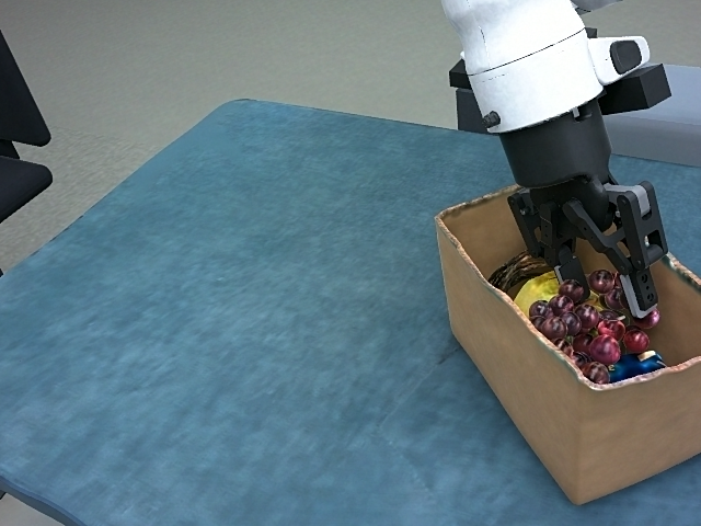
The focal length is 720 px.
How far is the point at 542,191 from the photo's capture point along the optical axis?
0.57 meters

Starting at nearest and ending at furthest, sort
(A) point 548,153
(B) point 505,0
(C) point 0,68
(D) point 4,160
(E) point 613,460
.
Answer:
(B) point 505,0, (A) point 548,153, (E) point 613,460, (C) point 0,68, (D) point 4,160

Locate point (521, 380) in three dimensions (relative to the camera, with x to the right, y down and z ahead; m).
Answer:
(0.140, 0.096, 0.586)

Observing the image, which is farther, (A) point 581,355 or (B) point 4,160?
(B) point 4,160

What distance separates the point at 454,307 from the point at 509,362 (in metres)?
0.11

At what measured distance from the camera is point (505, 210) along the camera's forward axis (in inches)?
26.43

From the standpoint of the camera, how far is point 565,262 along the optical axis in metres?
0.60

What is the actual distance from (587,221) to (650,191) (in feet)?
0.17

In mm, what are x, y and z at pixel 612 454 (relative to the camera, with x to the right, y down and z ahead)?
(200, 146, 547)

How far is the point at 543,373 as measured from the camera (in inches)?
21.12

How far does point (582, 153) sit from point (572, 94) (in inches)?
1.71

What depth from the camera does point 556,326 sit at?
527mm

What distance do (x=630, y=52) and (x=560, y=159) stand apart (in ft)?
0.33

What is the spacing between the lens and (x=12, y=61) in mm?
1613

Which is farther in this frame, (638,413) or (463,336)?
(463,336)

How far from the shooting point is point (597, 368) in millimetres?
516

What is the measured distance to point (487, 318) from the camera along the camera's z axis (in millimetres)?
609

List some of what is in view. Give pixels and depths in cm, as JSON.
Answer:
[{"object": "dark coiled cord", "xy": [492, 279], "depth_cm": 64.1}]
